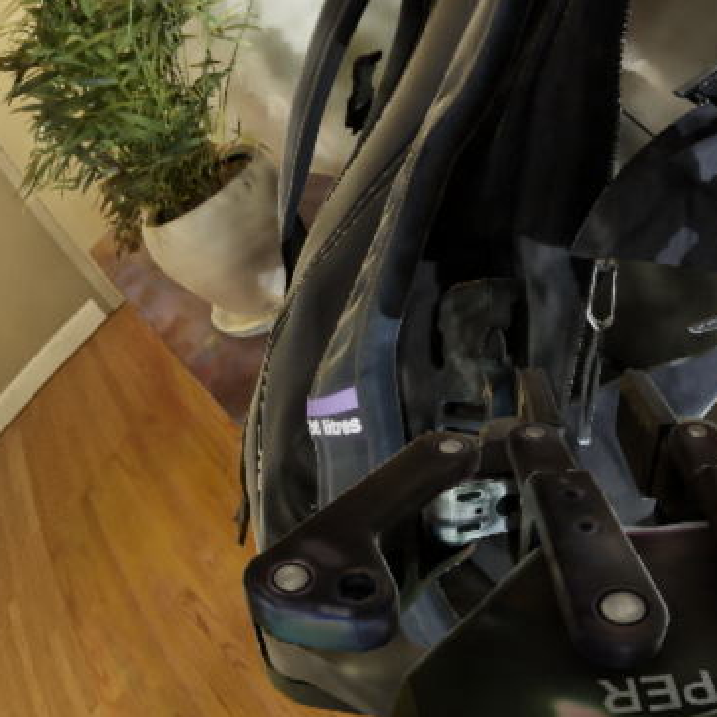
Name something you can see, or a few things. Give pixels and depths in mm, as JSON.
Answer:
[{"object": "backpack", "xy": [613, 60], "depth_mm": 115}, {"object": "green potted plant", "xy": [71, 48], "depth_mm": 452}]

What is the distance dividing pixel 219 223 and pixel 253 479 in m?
0.300

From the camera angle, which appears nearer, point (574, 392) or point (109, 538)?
point (574, 392)

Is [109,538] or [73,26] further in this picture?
[109,538]

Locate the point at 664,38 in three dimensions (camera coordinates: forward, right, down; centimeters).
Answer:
(24.6, 16.1, -17.6)

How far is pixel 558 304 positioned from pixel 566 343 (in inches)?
0.50

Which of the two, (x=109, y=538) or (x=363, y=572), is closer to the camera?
(x=363, y=572)

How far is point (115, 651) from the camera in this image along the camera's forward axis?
4.726 ft

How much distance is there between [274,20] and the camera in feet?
2.170

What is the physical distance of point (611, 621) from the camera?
6.1 centimetres

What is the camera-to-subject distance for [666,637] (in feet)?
0.208

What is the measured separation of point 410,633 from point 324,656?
136mm

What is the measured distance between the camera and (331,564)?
8.4 cm

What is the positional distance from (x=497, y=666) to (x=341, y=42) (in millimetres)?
296

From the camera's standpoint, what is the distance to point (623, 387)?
15.2 cm

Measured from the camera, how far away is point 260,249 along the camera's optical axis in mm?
576

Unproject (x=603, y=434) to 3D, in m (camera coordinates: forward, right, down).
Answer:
(0.177, 0.081, 0.026)

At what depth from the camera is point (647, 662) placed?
2.37 inches
